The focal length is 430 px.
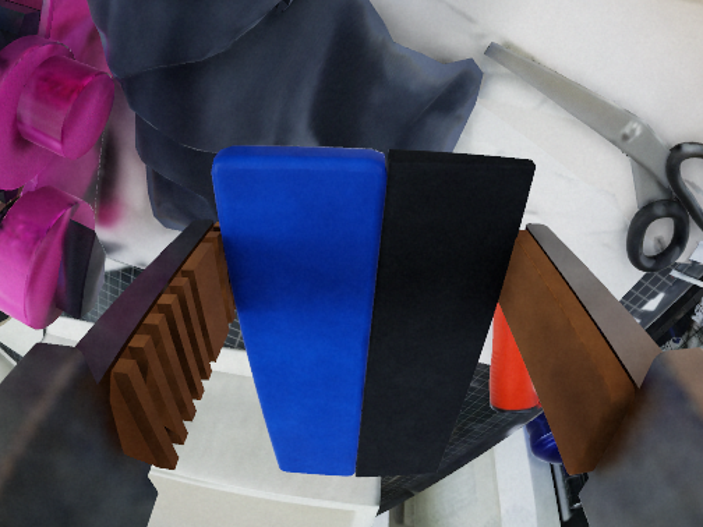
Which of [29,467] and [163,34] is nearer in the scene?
[29,467]

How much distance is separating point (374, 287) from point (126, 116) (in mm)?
206

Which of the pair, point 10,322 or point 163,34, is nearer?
point 163,34

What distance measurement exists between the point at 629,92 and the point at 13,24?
271 mm

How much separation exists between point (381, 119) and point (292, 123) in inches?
1.43

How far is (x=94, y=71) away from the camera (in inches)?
5.04

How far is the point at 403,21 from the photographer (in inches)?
6.59

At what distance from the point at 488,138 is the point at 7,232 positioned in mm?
230

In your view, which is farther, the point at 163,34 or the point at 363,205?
the point at 163,34

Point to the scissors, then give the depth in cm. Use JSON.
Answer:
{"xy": [622, 127], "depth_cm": 17.7}

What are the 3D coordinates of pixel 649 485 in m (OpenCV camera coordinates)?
(0.027, 0.021, 0.029)

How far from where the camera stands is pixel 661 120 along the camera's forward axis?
175 millimetres

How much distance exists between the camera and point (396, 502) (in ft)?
1.66

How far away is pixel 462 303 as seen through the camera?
0.07 m

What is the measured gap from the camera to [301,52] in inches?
6.36

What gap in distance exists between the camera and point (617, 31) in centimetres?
15.3

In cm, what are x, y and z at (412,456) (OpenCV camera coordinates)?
(1.6, 5.3, 10.8)

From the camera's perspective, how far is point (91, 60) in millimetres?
160
